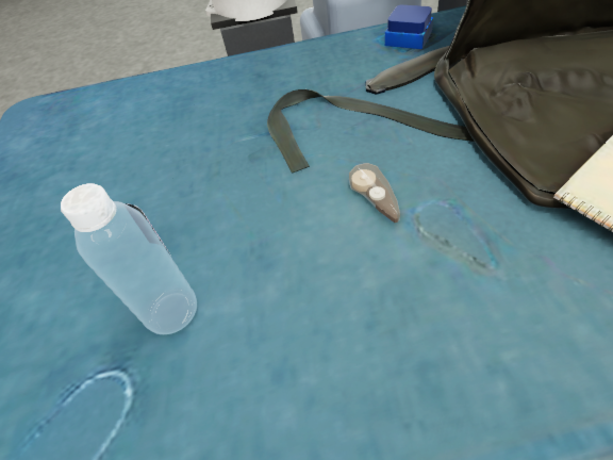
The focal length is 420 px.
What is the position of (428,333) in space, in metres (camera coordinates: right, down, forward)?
(0.107, 0.091, 0.369)

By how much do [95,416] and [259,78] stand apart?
1.735 feet

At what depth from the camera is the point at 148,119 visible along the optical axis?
646mm

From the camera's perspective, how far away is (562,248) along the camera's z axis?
1.335 feet

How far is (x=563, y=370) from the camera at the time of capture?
0.34 m

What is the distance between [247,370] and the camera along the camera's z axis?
1.211 ft

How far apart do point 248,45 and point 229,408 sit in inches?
28.53

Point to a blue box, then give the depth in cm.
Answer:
(403, 25), 66.2 cm

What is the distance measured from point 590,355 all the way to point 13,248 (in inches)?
23.86

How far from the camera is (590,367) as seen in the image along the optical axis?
333 millimetres

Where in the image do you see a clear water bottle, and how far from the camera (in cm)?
(132, 262), 31.6 cm

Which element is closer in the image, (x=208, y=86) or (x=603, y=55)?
(x=603, y=55)

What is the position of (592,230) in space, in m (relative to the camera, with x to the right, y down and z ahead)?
(0.285, 0.000, 0.416)

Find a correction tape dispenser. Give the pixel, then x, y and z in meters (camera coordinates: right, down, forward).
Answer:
(362, 176), at (0.065, -0.062, 0.485)

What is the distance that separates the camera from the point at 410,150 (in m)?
0.53

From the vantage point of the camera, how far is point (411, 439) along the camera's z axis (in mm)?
317

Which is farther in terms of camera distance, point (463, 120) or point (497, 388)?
point (463, 120)

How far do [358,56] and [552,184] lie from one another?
38.7 centimetres

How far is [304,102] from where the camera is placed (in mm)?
623

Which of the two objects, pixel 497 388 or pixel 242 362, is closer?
pixel 497 388
